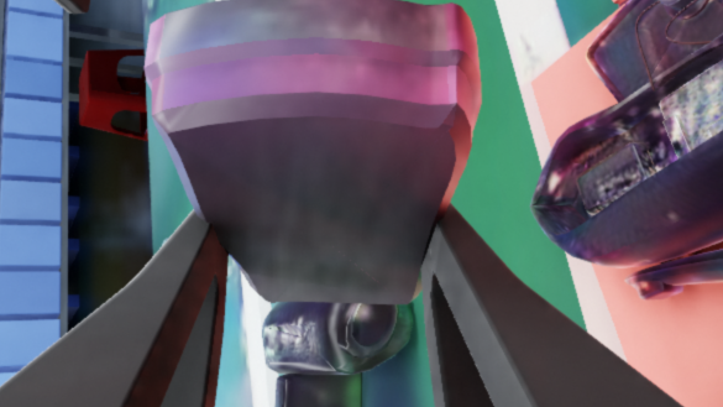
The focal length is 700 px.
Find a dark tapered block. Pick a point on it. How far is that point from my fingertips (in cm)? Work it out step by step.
Where the fingertips would meet: pixel (324, 218), depth ≈ 13.3 cm
Dark tapered block: pixel (307, 163), depth ≈ 9.5 cm
Forward = object depth − fingertip depth = 9.5 − 13.3 = -3.8 cm
Right of the fingertips ≈ -0.3 cm
Down from the fingertips ≈ -1.0 cm
Total distance = √(forward² + right² + down²) = √((-3.8)² + (-0.3)² + (-1.0)²) = 3.9 cm
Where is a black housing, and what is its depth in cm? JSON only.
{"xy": [648, 175], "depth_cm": 24.2}
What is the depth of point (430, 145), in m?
0.090
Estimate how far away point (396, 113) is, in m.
0.085
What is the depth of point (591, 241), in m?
0.248
